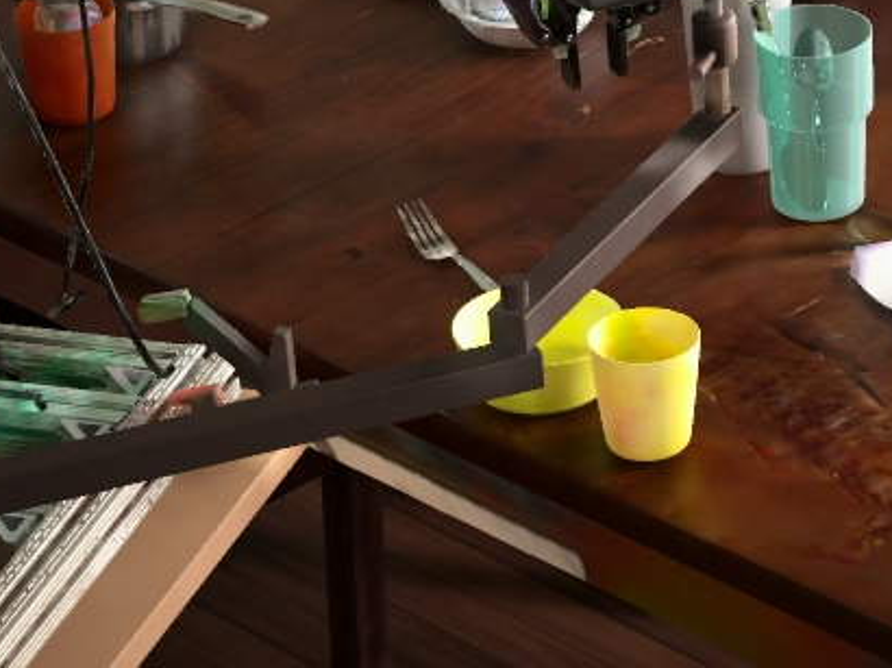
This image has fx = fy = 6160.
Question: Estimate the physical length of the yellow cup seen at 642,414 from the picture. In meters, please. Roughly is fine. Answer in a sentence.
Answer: In real life, the yellow cup seen at 642,414 is about 0.1 meters long.

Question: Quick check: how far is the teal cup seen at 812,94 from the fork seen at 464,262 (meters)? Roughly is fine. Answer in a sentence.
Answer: The teal cup seen at 812,94 and the fork seen at 464,262 are 0.3 meters apart.

